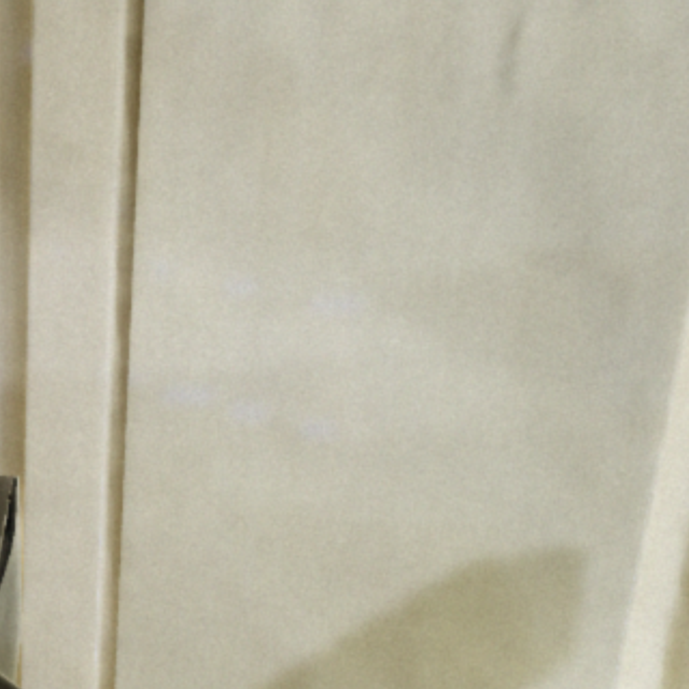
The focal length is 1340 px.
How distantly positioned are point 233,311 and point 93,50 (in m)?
0.050

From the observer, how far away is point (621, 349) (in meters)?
0.187

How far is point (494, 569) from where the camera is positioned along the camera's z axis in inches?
8.11

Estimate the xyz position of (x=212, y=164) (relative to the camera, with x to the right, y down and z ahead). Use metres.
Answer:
(-0.021, -0.029, 0.216)

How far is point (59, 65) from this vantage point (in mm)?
228

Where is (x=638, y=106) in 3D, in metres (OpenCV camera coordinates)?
(0.037, -0.030, 0.179)

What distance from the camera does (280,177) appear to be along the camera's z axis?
20.9 centimetres

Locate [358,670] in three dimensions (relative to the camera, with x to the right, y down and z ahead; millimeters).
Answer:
(2, 54, 224)

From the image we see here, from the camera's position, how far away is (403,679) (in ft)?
0.721

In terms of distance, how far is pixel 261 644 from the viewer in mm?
234

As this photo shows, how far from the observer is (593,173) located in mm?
184

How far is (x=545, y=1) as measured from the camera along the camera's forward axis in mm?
182

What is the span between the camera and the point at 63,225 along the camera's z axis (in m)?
0.237
